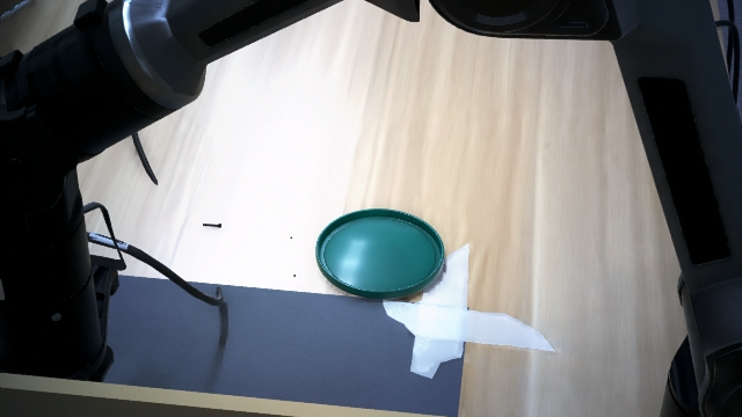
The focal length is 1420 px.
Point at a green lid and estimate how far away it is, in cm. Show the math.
Position in the image: (397, 261)
Edges: (315, 253), (444, 253)
Span in pixels = 444 - 315 = 129 px
True span ≈ 8.9 cm
Depth = focal length * true span / span in pixels = 1420 * 8.9 / 129 = 98.0 cm
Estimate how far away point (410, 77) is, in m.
1.151
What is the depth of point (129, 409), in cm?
29.2
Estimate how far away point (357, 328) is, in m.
0.928
